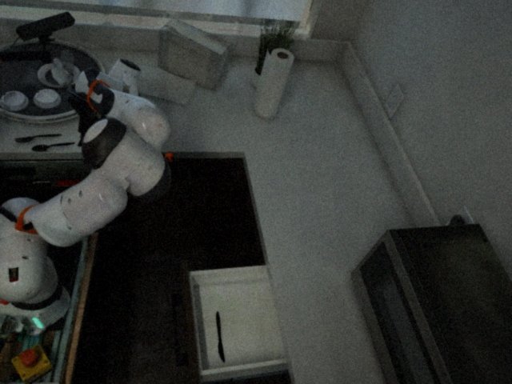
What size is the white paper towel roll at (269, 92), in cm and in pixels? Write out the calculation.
True size ≈ 29.4 cm
Opposite edges: (263, 118), (282, 48)
Size in pixels = √((282 − 263)² + (118 − 48)²) = 73 px
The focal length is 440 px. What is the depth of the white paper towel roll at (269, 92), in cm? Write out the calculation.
Depth = focal length × true size ÷ size in pixels = 440 × 29.4 ÷ 73 = 177.2 cm
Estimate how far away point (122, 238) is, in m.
2.04
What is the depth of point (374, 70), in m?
1.90
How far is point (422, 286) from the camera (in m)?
1.12
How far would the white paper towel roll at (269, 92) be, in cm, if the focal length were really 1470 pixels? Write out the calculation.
Depth = focal length × true size ÷ size in pixels = 1470 × 29.4 ÷ 73 = 592.0 cm
